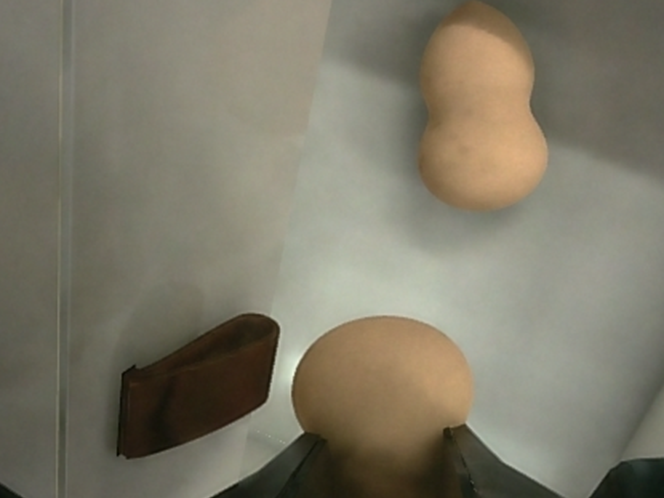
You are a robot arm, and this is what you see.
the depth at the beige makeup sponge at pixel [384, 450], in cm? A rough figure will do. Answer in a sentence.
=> From the viewpoint of this photo, the beige makeup sponge at pixel [384, 450] is 12 cm away.
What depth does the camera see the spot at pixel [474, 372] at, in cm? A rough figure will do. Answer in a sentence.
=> The range from the camera to the spot at pixel [474, 372] is 24 cm.
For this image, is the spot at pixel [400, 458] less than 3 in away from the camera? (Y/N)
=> N
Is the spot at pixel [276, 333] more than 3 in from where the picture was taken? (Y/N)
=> Y
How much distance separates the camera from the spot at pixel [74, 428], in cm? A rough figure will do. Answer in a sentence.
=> The spot at pixel [74, 428] lies at roughly 11 cm from the camera.
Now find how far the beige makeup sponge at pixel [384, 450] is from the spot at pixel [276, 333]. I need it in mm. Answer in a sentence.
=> Measured point to point, the spot at pixel [276, 333] and the beige makeup sponge at pixel [384, 450] are 38 mm apart.
